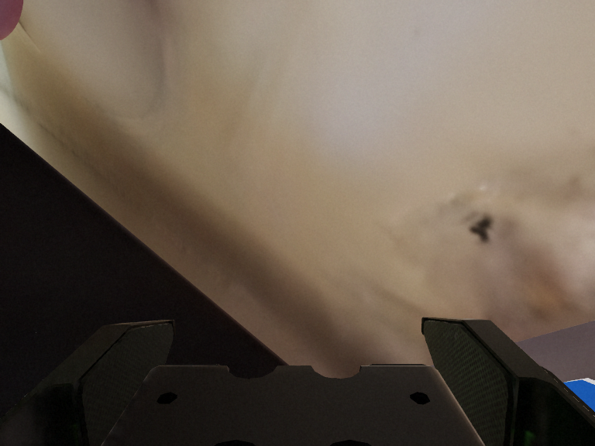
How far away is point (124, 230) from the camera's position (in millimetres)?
475

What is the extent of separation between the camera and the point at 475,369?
0.087 meters

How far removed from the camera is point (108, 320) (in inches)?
16.75

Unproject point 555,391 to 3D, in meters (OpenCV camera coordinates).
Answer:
(0.046, 0.030, 0.069)

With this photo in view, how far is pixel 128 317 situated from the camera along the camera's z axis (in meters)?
0.434

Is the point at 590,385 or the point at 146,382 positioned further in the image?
the point at 590,385

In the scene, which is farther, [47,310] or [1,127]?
[1,127]

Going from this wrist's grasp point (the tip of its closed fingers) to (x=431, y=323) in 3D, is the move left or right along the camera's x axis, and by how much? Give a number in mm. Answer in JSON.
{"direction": "right", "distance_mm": 41}

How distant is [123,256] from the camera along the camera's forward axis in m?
0.461

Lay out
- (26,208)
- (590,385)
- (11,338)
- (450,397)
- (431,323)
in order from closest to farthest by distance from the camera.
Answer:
1. (450,397)
2. (431,323)
3. (590,385)
4. (11,338)
5. (26,208)

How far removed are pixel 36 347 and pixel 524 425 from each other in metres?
0.454

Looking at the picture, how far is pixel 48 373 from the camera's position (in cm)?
38.6

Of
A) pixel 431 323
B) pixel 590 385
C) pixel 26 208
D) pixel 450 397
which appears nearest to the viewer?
pixel 450 397

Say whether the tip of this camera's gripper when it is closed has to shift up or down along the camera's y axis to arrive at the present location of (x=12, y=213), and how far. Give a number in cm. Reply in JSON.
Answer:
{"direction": "up", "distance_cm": 4.3}

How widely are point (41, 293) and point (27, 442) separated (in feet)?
1.371

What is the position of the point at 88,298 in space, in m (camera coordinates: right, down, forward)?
(-0.233, 0.084, 0.428)

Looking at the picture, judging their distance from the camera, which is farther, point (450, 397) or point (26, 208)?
point (26, 208)

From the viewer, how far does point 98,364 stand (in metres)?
0.081

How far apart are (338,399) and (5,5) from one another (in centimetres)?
41.7

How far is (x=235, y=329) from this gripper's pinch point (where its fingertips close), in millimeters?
363

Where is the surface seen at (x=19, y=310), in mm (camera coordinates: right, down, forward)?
(-290, 92, 401)

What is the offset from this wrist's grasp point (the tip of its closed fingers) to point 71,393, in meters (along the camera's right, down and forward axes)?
(-0.042, 0.000, -0.054)

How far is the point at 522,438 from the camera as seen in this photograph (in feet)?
0.243

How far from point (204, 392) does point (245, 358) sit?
0.445 m

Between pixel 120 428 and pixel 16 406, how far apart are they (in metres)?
0.047

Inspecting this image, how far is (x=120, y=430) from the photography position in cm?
3.5

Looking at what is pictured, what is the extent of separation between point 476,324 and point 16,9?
421 millimetres
